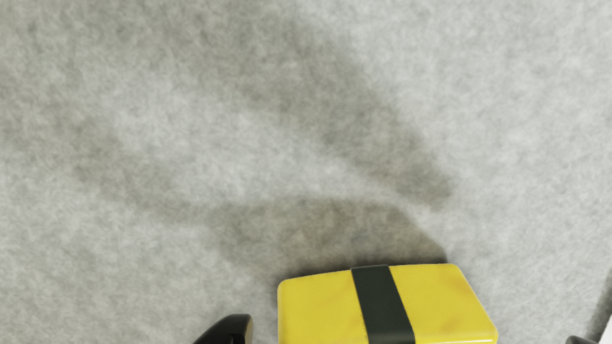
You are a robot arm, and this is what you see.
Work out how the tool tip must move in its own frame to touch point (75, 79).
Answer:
Move the gripper 52 mm to the left, 45 mm up and 17 mm forward.
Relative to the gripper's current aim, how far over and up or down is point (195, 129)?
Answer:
Adjust 29 mm to the left and 34 mm up.
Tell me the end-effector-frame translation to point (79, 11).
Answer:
The fingertips will meet point (79, 11) after a gripper-frame move of 49 mm to the left, 57 mm up and 18 mm forward.
